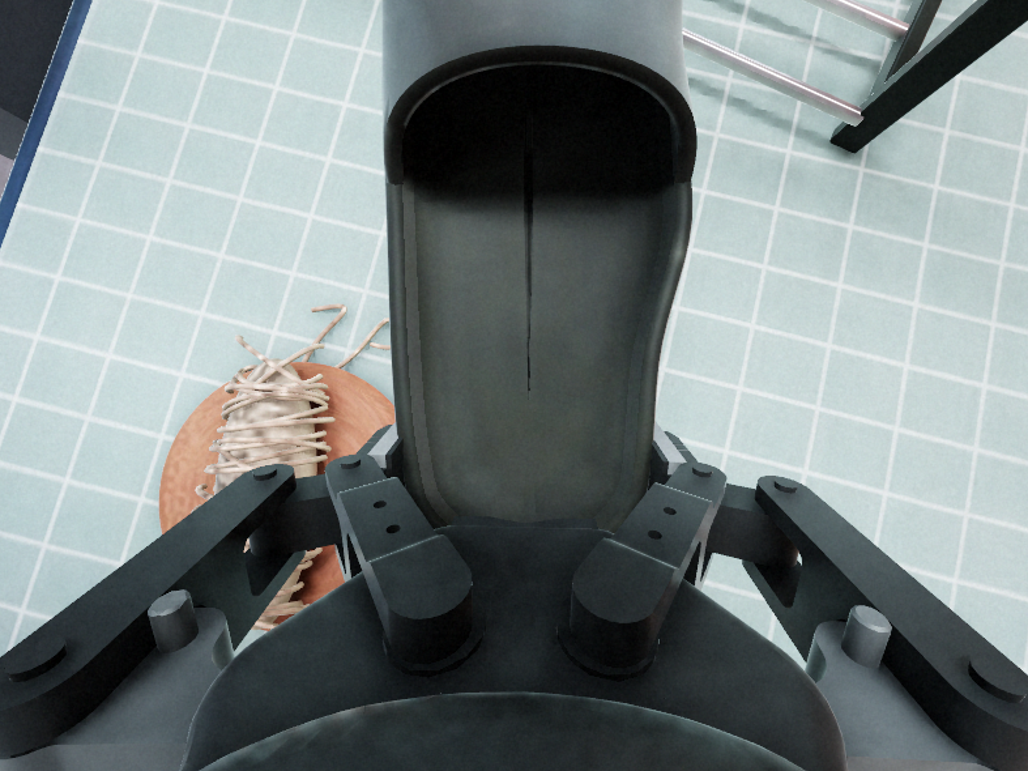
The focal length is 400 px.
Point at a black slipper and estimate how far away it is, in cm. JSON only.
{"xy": [537, 41], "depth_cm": 9.2}
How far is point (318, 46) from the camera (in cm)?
26.0
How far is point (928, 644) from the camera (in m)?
0.058
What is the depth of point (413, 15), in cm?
10.9
